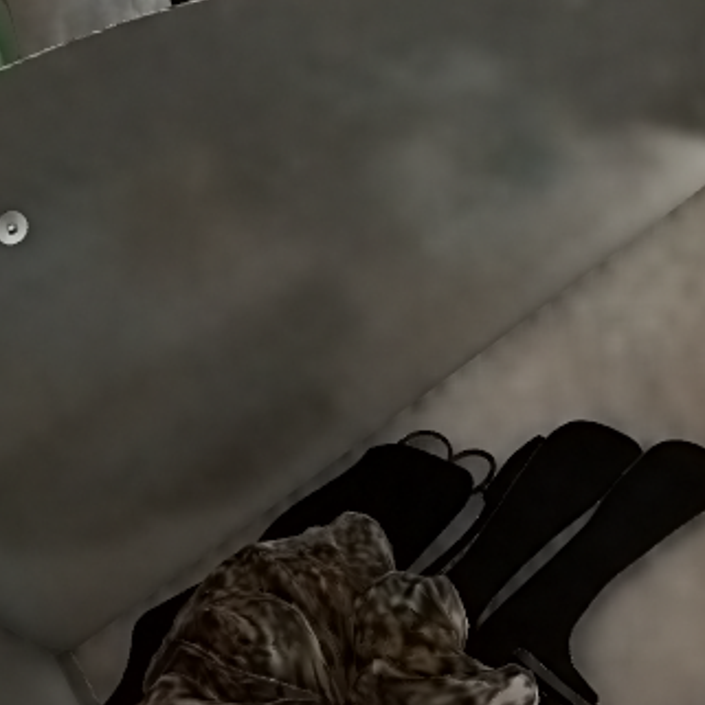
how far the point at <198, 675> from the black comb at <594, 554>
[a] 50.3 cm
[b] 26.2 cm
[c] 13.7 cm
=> c
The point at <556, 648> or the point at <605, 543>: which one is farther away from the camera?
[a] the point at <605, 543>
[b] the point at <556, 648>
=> a
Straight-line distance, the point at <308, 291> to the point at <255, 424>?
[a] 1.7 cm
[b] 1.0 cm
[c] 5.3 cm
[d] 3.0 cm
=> c
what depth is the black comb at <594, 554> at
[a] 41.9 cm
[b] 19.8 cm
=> b
